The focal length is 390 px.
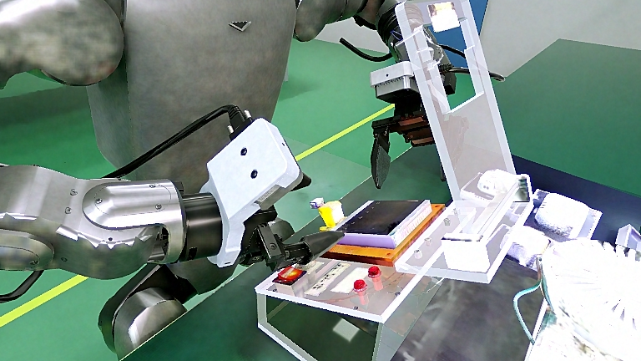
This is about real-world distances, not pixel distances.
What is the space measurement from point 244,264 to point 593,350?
512 millimetres

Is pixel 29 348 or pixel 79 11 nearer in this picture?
pixel 79 11

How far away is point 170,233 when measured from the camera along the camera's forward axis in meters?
0.249

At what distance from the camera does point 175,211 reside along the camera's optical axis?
0.827 feet

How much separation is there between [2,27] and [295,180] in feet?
0.670

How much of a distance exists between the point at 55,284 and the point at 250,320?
1332 millimetres

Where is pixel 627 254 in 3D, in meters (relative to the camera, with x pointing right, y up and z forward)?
(0.294, -0.071, 0.369)

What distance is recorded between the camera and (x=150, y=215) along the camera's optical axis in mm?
242

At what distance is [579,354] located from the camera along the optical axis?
0.295 metres

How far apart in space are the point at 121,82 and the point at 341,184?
1.837m

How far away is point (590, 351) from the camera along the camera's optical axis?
0.298 meters

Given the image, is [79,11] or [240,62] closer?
[79,11]

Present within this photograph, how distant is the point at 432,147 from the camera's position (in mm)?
908

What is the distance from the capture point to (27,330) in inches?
49.16

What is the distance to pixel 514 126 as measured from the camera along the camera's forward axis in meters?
1.055

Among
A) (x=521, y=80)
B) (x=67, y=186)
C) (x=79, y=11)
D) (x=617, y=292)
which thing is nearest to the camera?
(x=67, y=186)

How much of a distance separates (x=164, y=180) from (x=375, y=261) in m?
0.214

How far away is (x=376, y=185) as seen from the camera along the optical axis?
449 mm

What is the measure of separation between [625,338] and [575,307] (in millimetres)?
34

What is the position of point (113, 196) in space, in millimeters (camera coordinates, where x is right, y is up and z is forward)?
(-127, -10, 236)

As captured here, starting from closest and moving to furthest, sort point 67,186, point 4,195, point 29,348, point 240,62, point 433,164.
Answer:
point 4,195 < point 67,186 < point 240,62 < point 433,164 < point 29,348

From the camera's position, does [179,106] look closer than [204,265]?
Yes

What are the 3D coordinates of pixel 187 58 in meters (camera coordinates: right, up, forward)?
(-0.117, 0.108, 0.340)
